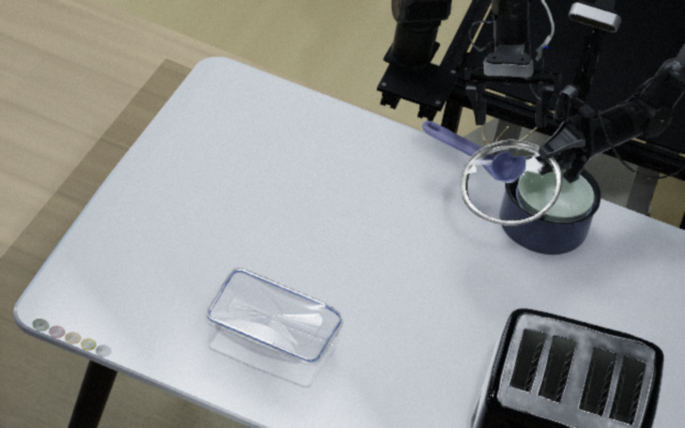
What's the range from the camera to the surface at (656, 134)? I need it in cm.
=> 407cm
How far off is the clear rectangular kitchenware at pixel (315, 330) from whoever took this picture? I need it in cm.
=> 378cm
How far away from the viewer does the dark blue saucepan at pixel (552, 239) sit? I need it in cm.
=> 404cm
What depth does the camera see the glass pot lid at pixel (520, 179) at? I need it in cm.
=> 393cm
